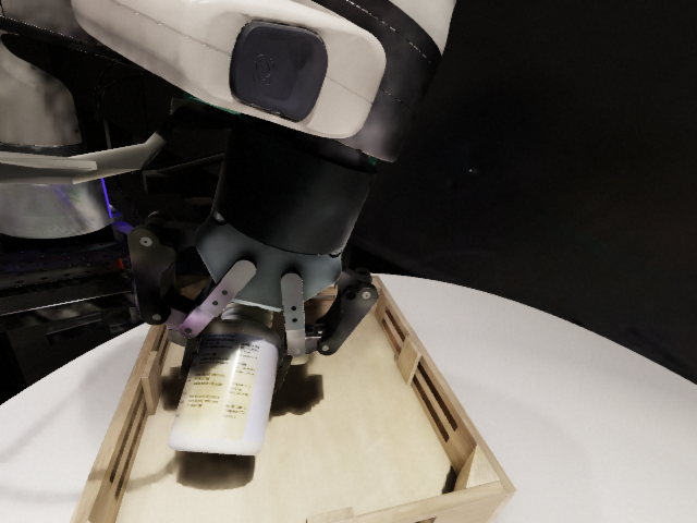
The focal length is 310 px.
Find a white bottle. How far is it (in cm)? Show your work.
Pixel: (223, 376)
Opposite edges: (188, 372), (273, 388)
Apparent size = √((273 - 188)² + (388 - 372)²) = 86 px
Real size ≈ 5.3 cm
Distance = focal length · real size / apparent size = 310 · 5.3 / 86 = 19.1 cm
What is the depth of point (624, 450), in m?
0.33
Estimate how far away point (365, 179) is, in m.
0.14
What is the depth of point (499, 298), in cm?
58.1
